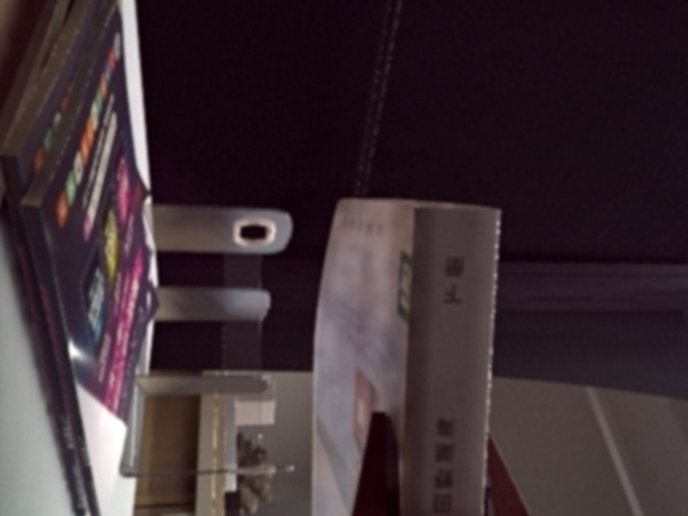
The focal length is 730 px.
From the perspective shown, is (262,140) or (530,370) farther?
(530,370)

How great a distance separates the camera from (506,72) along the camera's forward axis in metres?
1.73

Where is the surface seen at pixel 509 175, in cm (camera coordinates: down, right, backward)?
(-22.3, 44.8, -195.8)

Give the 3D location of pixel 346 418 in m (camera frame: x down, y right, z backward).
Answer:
(0.056, 0.001, -0.260)

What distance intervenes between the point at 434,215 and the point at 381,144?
1717 millimetres

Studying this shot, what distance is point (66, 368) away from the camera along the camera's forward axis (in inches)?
13.79

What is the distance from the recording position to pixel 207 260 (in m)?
1.99

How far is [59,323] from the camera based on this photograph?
1.078 feet

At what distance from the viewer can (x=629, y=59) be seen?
1.74 meters

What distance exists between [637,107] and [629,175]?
21.9cm

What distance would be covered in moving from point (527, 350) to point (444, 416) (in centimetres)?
205.9

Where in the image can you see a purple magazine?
(93,176)

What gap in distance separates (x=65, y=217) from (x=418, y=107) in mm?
1528

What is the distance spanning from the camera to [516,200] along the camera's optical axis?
205.5cm

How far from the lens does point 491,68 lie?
1.72m

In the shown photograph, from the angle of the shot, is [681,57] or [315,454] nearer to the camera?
[315,454]

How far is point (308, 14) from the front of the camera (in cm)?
157.2

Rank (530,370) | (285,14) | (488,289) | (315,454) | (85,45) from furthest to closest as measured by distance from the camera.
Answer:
(530,370), (285,14), (85,45), (315,454), (488,289)
